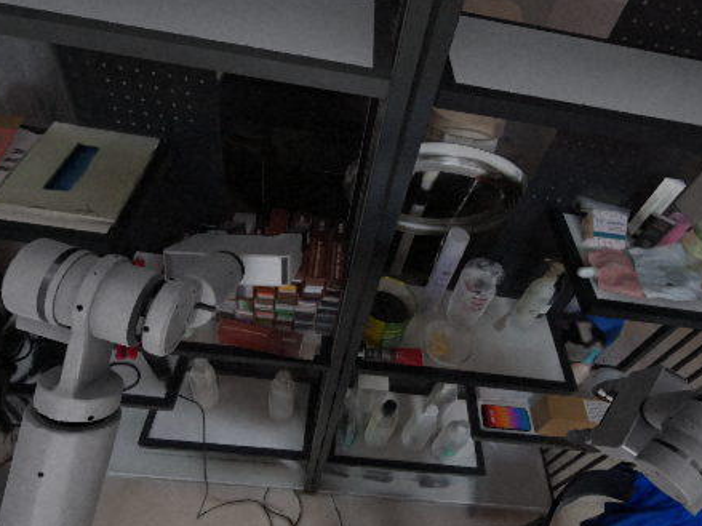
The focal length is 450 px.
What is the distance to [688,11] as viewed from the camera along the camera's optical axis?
732mm

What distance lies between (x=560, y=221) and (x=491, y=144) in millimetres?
234

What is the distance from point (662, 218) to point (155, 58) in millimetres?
986

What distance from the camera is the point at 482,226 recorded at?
130.6 cm

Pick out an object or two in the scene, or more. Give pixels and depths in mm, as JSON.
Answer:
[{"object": "dye box", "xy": [338, 247], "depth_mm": 996}, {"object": "cream pump bottle", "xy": [531, 302], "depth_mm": 1115}, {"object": "translucent bottle", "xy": [283, 398], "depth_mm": 1440}]

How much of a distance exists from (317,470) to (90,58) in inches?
53.56

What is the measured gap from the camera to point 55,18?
0.515 meters

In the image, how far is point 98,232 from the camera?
0.785 meters

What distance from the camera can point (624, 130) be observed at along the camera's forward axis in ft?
1.862

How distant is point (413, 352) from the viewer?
1.072 m

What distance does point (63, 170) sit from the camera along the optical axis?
852 millimetres

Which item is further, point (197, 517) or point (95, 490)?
point (197, 517)

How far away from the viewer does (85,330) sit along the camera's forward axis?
358 mm

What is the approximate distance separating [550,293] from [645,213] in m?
0.266

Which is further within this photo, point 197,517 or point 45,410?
point 197,517

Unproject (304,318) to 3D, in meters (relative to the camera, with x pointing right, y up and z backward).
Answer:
(-0.105, -0.129, -1.041)

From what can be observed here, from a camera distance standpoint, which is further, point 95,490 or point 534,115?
point 534,115

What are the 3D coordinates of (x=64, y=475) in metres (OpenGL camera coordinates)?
(-0.233, -0.174, -0.375)
